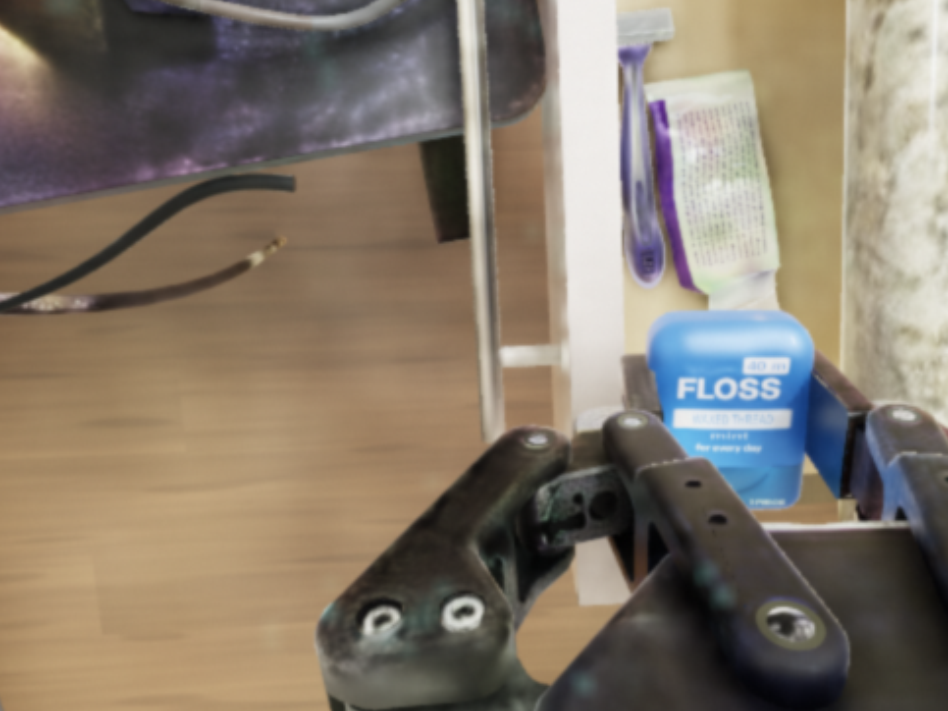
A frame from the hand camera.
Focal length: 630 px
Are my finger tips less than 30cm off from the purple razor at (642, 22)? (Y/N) Y
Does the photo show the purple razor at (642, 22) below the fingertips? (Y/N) N
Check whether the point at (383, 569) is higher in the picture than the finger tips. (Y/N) N
